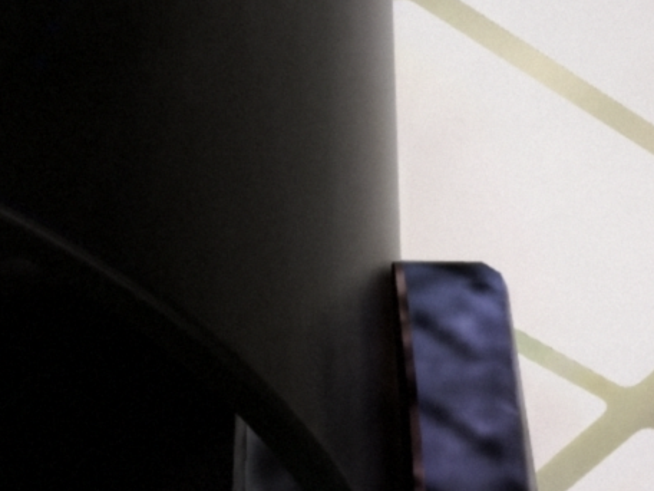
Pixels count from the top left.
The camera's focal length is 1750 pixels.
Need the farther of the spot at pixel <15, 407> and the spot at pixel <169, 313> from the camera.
spot at pixel <15, 407>
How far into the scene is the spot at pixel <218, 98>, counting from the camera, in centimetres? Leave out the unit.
9.1
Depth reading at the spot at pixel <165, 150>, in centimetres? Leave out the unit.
8.4
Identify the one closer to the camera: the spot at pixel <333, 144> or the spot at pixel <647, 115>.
spot at pixel <333, 144>
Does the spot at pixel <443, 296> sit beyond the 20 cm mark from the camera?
Nope
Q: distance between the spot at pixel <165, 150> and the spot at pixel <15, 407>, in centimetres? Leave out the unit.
8.2
